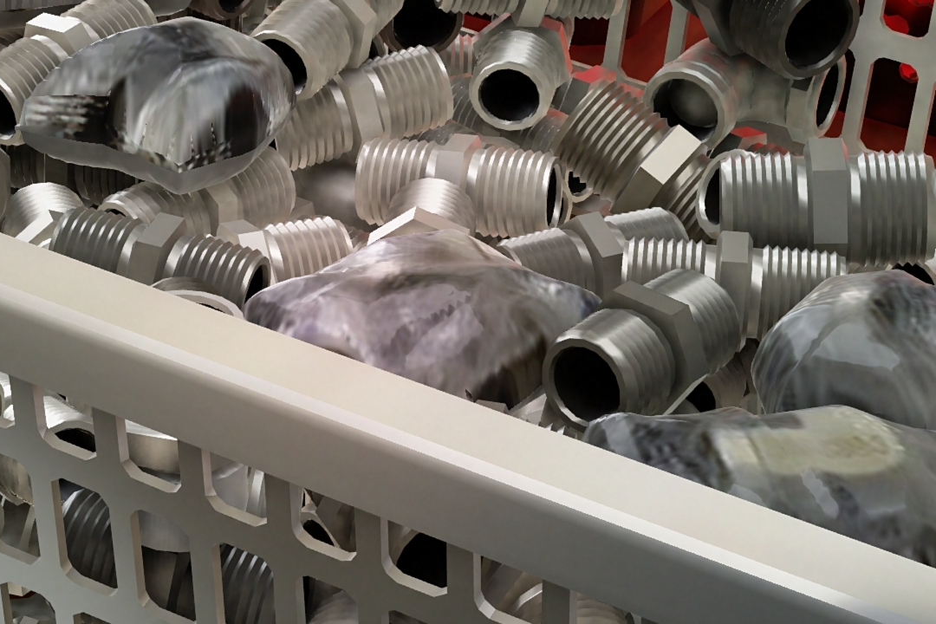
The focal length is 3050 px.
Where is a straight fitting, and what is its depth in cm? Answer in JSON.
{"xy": [634, 348], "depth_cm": 54.4}
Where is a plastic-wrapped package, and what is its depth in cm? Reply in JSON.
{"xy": [155, 114], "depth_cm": 61.8}
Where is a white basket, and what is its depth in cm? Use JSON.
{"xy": [542, 511], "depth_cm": 42.1}
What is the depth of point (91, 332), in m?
0.453
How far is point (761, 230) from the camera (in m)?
0.598
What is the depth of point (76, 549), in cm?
52.4
